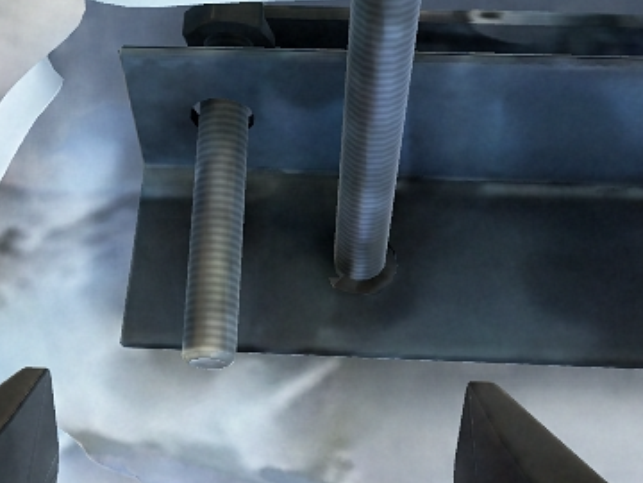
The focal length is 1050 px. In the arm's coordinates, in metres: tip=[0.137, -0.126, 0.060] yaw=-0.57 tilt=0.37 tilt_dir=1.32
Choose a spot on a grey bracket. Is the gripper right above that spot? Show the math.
Grey bracket: at (592, 160)
Going straight down, the gripper lands at: (299, 314)
Offset right in the image ~ 0.044 m
Offset up in the image ~ 0.024 m
Image right, in the arm's axes = (cos(yaw), sin(yaw)) = (cos(-0.57), sin(-0.57)) = (0.842, -0.540)
Image up, in the arm's axes = (-sin(yaw), cos(yaw)) = (0.540, 0.842)
Move = offset right * image right + offset up * image up = 0.044 * (0.842, -0.540) + 0.024 * (0.540, 0.842) = (0.050, -0.004) m
Target = tip + move = (0.137, -0.126) + (0.050, -0.004) = (0.187, -0.130) m
Length of the move = sqrt(0.050**2 + (-0.004)**2) = 0.050 m
Lined up (within 0.02 m)? 0.050 >= 0.02, so no
